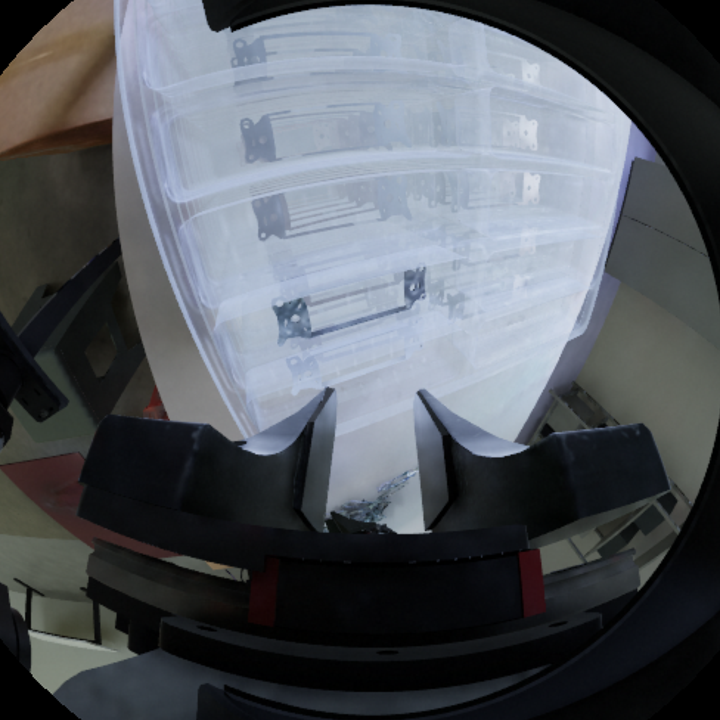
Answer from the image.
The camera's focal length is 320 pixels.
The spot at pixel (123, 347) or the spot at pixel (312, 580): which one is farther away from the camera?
the spot at pixel (123, 347)

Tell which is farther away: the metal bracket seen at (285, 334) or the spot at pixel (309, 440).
the metal bracket seen at (285, 334)

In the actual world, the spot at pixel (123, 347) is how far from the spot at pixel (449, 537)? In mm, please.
1172 mm

